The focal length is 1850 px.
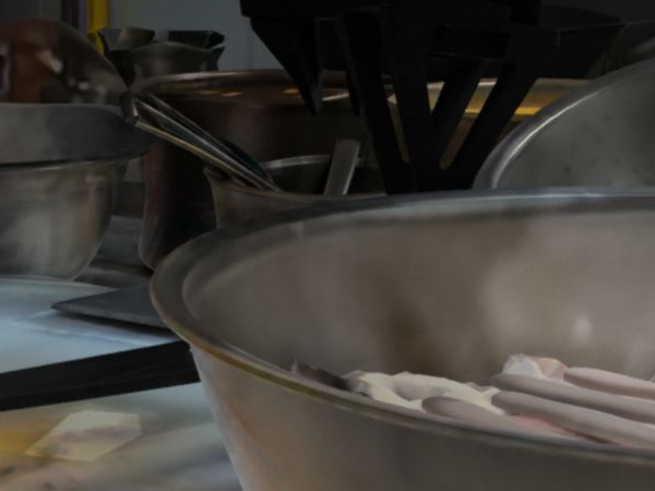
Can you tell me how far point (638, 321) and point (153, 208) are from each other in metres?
0.518

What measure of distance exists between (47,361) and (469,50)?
0.816ft

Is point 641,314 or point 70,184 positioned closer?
point 641,314

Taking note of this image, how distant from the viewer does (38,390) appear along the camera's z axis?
0.712m

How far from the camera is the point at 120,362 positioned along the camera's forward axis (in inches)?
28.81

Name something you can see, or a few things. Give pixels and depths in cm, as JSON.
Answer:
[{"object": "long pale food strip", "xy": [638, 439], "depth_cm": 56.9}]

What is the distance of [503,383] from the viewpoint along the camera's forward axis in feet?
2.023

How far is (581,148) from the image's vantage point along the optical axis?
3.167 ft

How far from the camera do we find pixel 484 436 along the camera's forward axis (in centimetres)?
38.2

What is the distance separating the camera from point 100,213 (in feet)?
3.460

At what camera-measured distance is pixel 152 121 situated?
1132 millimetres

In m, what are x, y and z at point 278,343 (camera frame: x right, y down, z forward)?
(-0.016, 0.032, 0.603)

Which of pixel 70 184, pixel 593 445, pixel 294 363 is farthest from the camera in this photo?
pixel 70 184

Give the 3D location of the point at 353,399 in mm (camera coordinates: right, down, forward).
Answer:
(6, 34, 404)

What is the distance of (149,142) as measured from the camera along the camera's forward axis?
106.1 cm

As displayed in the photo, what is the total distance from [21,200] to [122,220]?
0.352m

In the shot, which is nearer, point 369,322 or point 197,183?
point 369,322

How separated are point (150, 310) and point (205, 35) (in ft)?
6.886
